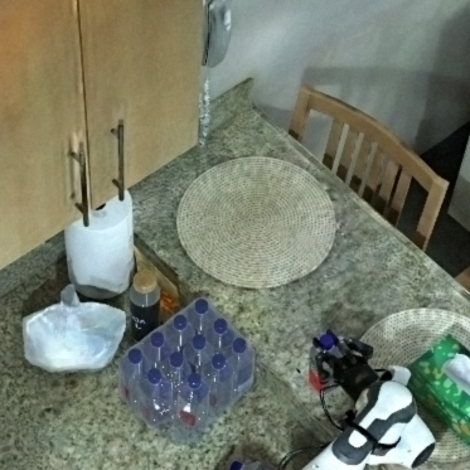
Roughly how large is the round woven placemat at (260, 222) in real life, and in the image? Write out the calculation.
Real size: about 38.4 cm
Opposite edges: (176, 222), (336, 222)
Size in the image = 336 - 176 = 160 px
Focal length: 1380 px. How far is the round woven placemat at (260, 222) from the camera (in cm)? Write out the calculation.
Depth = focal length * real size / size in the image = 1380 * 38.4 / 160 = 331.2 cm
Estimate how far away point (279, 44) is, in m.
3.458
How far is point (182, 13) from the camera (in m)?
2.496
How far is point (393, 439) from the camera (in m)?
2.658
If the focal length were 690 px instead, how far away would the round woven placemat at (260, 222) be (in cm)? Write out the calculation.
Depth = focal length * real size / size in the image = 690 * 38.4 / 160 = 165.6 cm
